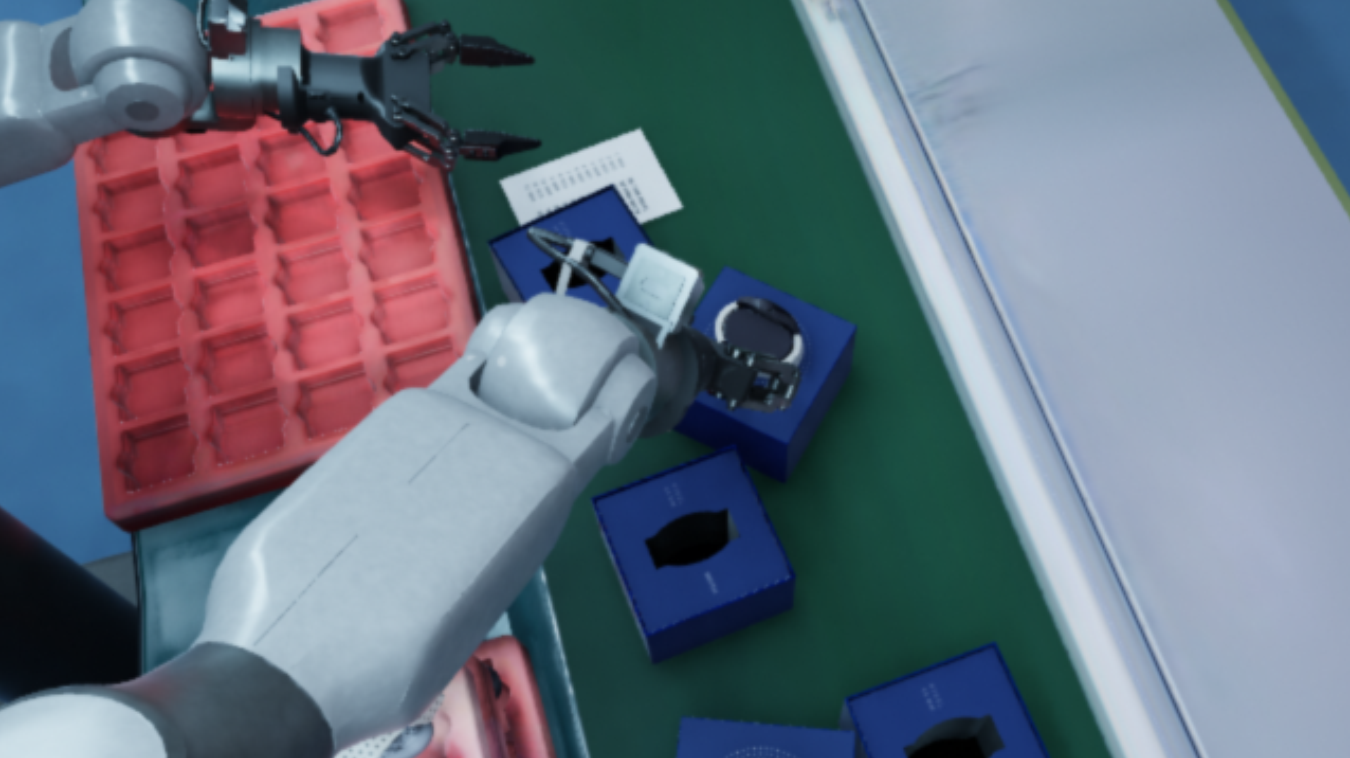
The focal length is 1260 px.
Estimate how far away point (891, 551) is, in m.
1.04
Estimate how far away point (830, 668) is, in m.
0.99
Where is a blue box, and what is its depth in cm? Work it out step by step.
Pixel: (688, 598)
Edges: (663, 470), (729, 634)
Size in pixels = √((729 − 663)² + (634 − 470)²) = 177 px
True size ≈ 14.0 cm
Depth = focal length × true size / size in pixels = 1260 × 14.0 / 177 = 99.7 cm
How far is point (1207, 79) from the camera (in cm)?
126.1
